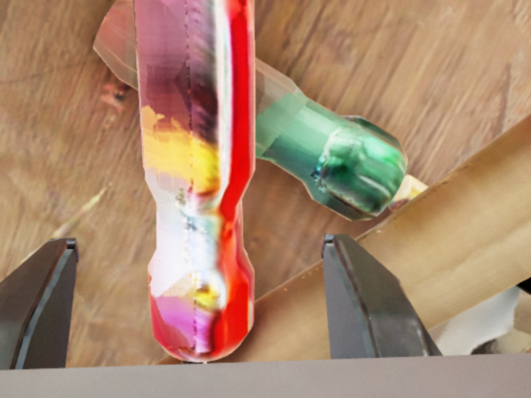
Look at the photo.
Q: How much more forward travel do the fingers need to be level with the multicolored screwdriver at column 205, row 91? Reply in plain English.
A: Along where the gripper points, the separation between its tips and the multicolored screwdriver at column 205, row 91 is 2 cm.
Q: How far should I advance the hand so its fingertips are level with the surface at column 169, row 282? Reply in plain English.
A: The forward offset of the surface at column 169, row 282 from the gripper's fingertips along the approach axis is 1 cm.
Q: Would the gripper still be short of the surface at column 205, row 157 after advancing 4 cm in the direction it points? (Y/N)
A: N
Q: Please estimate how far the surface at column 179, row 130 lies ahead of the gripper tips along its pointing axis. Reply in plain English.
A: Along the gripper's pointing direction, the surface at column 179, row 130 lies ahead of the fingertips by 2 cm.
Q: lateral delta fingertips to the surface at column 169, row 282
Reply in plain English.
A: The horizontal offset in the image from the tool tip to the surface at column 169, row 282 is 1 cm to the left.
